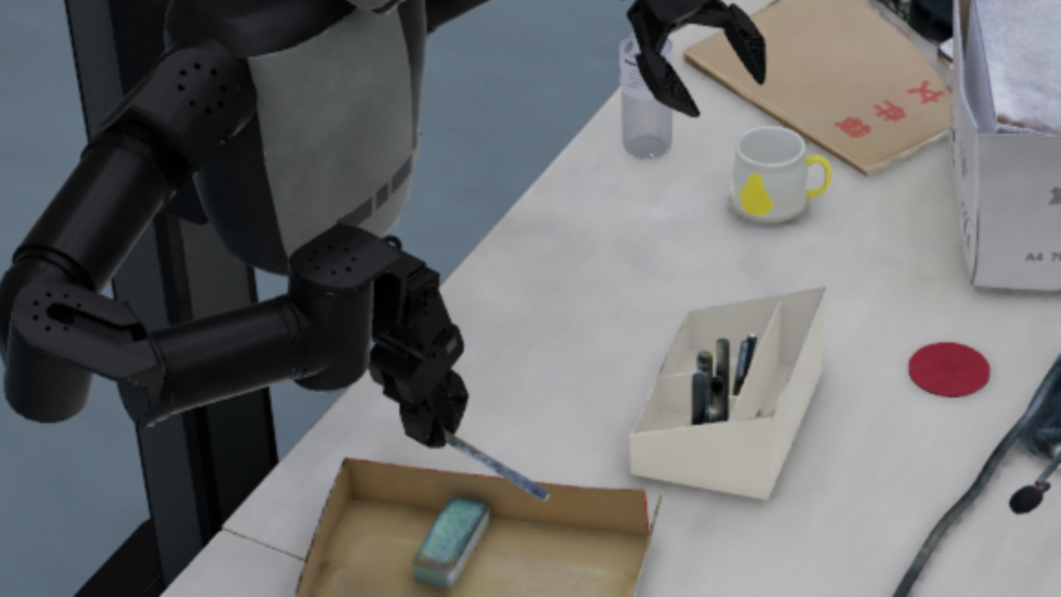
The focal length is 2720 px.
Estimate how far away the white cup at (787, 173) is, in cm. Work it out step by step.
Actual span ≈ 12.1 cm
Opposite edges: (731, 173), (831, 173)
Apparent span = 831 - 731 = 100 px
Depth = focal length · actual span / apparent span = 2720 · 12.1 / 100 = 329.1 cm
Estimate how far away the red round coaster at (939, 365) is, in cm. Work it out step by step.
Actual span ≈ 8.9 cm
Opposite edges: (909, 369), (989, 369)
Apparent span = 989 - 909 = 80 px
Depth = focal length · actual span / apparent span = 2720 · 8.9 / 80 = 302.6 cm
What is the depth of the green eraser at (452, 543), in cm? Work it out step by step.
Actual span ≈ 5.3 cm
Opposite edges: (428, 529), (472, 554)
Apparent span = √((472 - 428)² + (554 - 529)²) = 51 px
Depth = focal length · actual span / apparent span = 2720 · 5.3 / 51 = 282.7 cm
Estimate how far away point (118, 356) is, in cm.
229.9
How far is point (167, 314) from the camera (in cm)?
299.0
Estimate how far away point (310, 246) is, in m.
2.434
